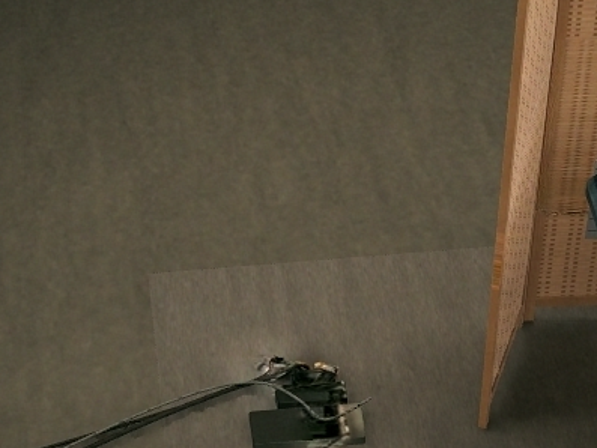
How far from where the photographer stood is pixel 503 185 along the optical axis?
170.76 inches

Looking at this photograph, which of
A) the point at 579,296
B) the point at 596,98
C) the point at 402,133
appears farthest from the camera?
the point at 402,133

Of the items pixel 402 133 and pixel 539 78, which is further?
pixel 402 133

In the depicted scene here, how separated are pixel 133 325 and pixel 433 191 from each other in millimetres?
1051

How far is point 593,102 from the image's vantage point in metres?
4.709

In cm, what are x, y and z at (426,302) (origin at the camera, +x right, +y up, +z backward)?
(35.7, -22.1, -520.4)

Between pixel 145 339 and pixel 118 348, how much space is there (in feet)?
0.262

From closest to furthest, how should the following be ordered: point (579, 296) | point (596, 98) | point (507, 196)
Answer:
point (507, 196) → point (596, 98) → point (579, 296)

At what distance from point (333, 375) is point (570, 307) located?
0.743 metres

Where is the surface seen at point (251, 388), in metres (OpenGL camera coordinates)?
(-0.124, -0.436, -4.934)

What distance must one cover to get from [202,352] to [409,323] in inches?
22.80

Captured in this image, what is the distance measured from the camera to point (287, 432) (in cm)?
476.7

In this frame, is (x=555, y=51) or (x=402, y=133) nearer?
(x=555, y=51)

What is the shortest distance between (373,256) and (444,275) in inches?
8.52

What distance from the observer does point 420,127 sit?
5.856m

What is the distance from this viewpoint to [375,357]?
5031 mm

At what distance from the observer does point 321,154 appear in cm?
574.3

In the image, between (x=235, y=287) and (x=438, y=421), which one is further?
(x=235, y=287)

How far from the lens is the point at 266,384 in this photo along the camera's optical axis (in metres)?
4.878

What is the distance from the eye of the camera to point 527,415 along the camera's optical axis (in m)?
4.858

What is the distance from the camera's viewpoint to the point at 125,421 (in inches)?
189.11

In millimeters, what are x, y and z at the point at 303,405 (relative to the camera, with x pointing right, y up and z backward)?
(12, -472, -4851)

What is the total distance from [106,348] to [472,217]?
1.184 m
